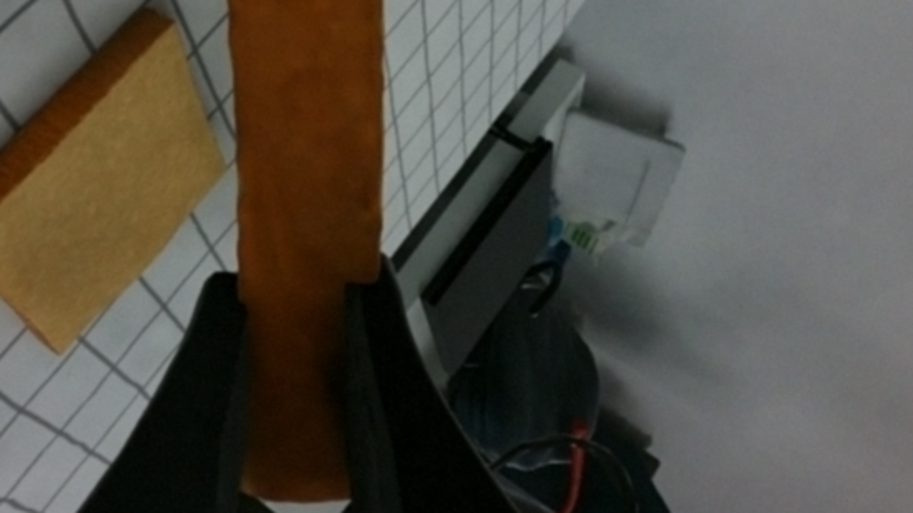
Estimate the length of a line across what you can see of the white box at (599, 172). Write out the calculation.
Actual size ≈ 14.1 cm
Edge pixels: (556, 156), (666, 197)
Size in the image = √((666 − 556)² + (197 − 156)²) = 117 px
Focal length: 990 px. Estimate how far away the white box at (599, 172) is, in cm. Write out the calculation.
Distance from the camera = focal length × actual size / size in the image = 990 × 14.1 / 117 = 119.3 cm
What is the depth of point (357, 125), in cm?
11.4
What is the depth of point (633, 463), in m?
1.919
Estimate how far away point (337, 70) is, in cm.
11.0
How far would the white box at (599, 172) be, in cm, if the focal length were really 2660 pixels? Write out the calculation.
Distance from the camera = focal length × actual size / size in the image = 2660 × 14.1 / 117 = 320.6 cm
